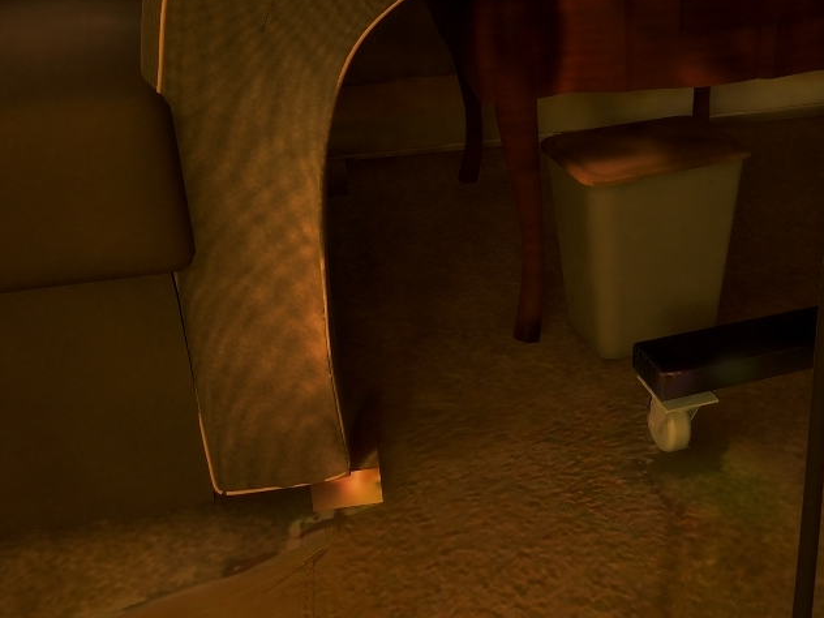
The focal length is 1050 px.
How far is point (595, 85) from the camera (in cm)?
122.0
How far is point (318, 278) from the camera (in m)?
0.94
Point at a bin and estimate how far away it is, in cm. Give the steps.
Location: (659, 244)
Edges: (560, 257), (726, 260)
Span in pixels = √((726 - 560)² + (260 - 257)²) = 166 px
Physical span ≈ 20.5 cm
Depth = focal length · physical span / span in pixels = 1050 · 20.5 / 166 = 129.7 cm
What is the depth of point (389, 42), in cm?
191.2
